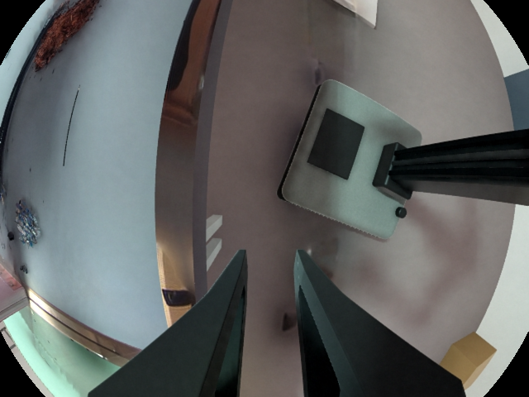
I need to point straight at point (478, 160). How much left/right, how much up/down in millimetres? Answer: right by 403, then up by 12
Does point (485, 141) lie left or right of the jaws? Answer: right
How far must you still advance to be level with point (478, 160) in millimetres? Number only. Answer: 172
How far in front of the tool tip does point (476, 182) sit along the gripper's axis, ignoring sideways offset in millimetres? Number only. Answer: 152
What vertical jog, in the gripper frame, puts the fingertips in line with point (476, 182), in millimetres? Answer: down by 24
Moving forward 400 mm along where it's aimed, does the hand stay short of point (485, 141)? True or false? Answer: False.
